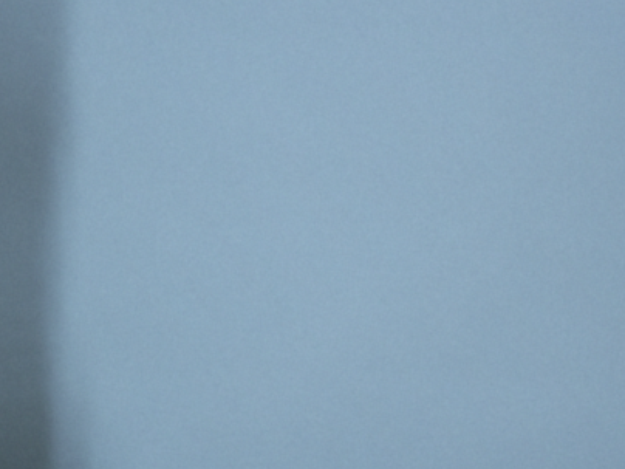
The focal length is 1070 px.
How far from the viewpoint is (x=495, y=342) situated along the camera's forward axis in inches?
3.65

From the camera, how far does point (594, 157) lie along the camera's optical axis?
0.088 m

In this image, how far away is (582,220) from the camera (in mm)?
90

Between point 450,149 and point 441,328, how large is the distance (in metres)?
0.016

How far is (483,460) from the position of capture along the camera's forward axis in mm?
96

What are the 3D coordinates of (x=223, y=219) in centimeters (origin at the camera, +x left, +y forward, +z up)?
(0.7, 8.7, 0.1)

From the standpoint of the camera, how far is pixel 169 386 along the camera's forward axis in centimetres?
9.2

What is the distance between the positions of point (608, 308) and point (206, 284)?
3.4cm

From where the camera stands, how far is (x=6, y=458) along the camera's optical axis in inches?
3.68

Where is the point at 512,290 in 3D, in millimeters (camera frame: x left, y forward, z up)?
(-17, 91, -5)

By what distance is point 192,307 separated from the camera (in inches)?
3.53

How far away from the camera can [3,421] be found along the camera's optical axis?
0.092m

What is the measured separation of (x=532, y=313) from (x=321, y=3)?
32 mm

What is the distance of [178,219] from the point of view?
0.087 metres

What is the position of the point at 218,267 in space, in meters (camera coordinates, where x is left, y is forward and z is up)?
(0.008, 0.089, -0.003)

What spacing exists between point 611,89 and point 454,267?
0.061 feet
